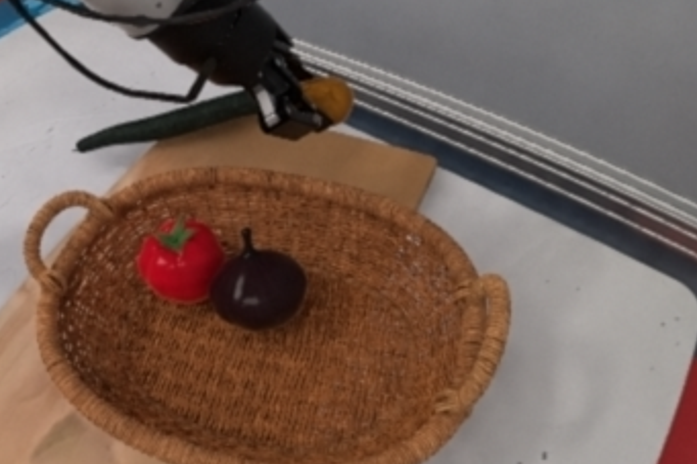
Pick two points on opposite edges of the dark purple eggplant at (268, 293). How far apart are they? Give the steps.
True size ≈ 7.7 cm
Edges: (222, 265), (299, 312)
Apparent size = √((299 − 222)² + (312 − 265)²) = 90 px
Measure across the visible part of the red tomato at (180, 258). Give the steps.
True size ≈ 8.0 cm
Edges: (161, 298), (200, 220)
Apparent size = √((200 − 161)² + (298 − 220)²) = 87 px
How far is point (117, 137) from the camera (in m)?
0.642
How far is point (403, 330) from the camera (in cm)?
46.1
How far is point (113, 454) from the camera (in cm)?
37.2
